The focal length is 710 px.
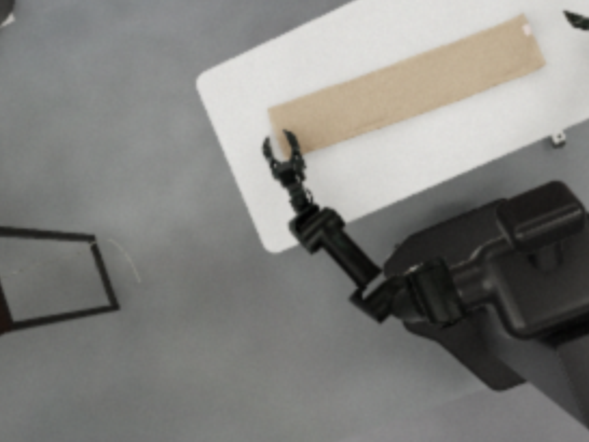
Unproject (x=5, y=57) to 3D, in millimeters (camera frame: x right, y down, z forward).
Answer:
(-1281, -724, 3066)

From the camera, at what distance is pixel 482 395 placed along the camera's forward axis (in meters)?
2.776

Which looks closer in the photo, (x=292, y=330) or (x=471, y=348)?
(x=471, y=348)

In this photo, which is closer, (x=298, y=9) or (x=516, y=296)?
(x=516, y=296)

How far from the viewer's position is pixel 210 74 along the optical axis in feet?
7.064

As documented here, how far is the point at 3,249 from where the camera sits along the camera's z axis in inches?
118.86

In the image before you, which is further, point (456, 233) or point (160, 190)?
point (160, 190)

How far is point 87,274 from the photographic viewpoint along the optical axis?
297.2 centimetres

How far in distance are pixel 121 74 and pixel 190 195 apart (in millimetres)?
608

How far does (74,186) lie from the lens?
9.840ft

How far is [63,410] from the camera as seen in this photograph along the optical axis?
2.951 metres

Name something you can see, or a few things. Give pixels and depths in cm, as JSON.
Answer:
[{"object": "brown towel", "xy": [430, 70], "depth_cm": 207.4}]

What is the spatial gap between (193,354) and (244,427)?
36.3 cm

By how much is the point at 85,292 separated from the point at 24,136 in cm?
73.3

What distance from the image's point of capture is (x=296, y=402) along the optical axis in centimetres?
285.0

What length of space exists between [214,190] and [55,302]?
2.764ft

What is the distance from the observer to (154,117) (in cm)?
297.8

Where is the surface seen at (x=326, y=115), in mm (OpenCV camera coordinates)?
(91, -311, 2095)
